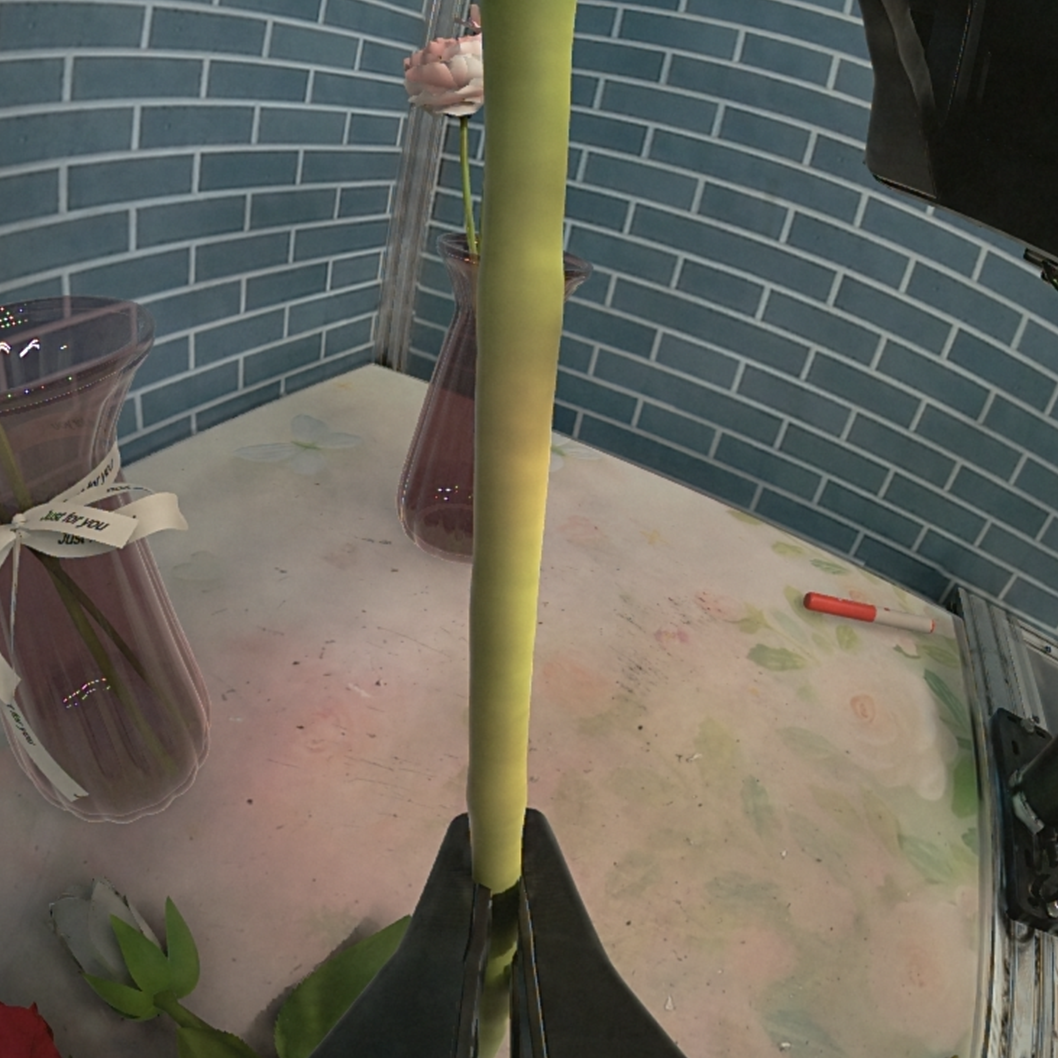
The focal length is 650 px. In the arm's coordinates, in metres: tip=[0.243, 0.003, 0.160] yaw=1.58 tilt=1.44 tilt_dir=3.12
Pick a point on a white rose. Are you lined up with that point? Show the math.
White rose: at (87, 925)
Where the gripper would land if lowered vertically: (412, 1039)
Error right in the picture: about -0.128 m
Error up in the picture: about 0.012 m
Picture right, in the arm's axes = (cos(yaw), sin(yaw)) = (cos(1.58), sin(1.58)) = (-0.009, 1.000)
Picture up, in the arm's axes = (-sin(yaw), cos(yaw)) = (-1.000, -0.009)
Move = error right * picture right + error up * picture up = -0.128 * (-0.009, 1.000) + 0.012 * (-1.000, -0.009) = (-0.011, -0.128) m
New position = tip + move = (0.243, 0.003) + (-0.011, -0.128) = (0.232, -0.125) m
Length of the move = sqrt((-0.011)^2 + (-0.128)^2) = 0.128 m
Lined up (within 0.02 m)? 0.128 >= 0.02, so no
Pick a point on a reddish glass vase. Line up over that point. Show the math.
Reddish glass vase: at (41, 544)
Where the gripper would land if lowered vertically: (412, 1039)
Error right in the picture: about -0.138 m
Error up in the picture: about 0.085 m
Picture right, in the arm's axes = (cos(yaw), sin(yaw)) = (cos(1.58), sin(1.58)) = (-0.009, 1.000)
Picture up, in the arm's axes = (-sin(yaw), cos(yaw)) = (-1.000, -0.009)
Move = error right * picture right + error up * picture up = -0.138 * (-0.009, 1.000) + 0.085 * (-1.000, -0.009) = (-0.084, -0.139) m
New position = tip + move = (0.243, 0.003) + (-0.084, -0.139) = (0.159, -0.136) m
Length of the move = sqrt((-0.084)^2 + (-0.139)^2) = 0.162 m
Lined up before moving (within 0.02 m)? 0.162 >= 0.02, so no
